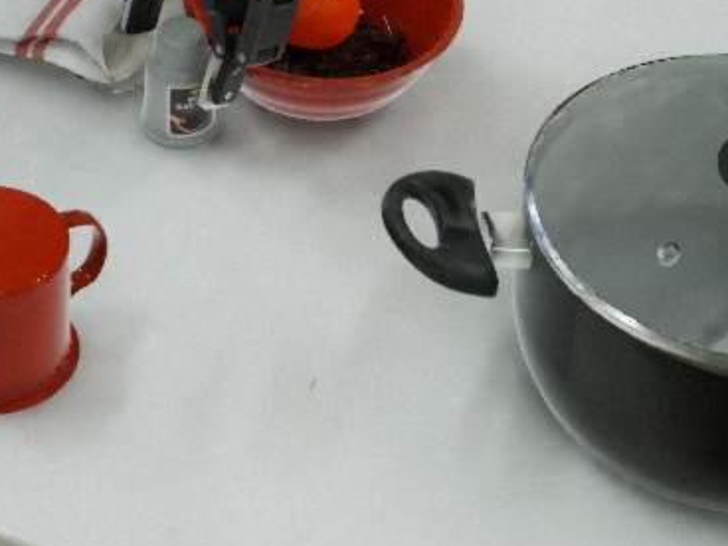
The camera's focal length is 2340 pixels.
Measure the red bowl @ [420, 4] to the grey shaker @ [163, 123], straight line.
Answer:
0.18 m or so.
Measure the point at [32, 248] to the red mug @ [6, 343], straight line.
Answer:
0.05 m or so.
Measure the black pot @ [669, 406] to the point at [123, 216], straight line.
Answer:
0.34 m or so.
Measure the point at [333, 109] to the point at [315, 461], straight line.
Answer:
0.24 m or so.
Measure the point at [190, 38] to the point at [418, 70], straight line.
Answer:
0.13 m or so.
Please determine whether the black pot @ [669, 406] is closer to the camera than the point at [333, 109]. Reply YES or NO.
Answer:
YES
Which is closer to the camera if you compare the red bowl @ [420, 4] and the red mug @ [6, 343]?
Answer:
The red mug is closest.
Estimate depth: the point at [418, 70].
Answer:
I'd estimate 1.33 m.
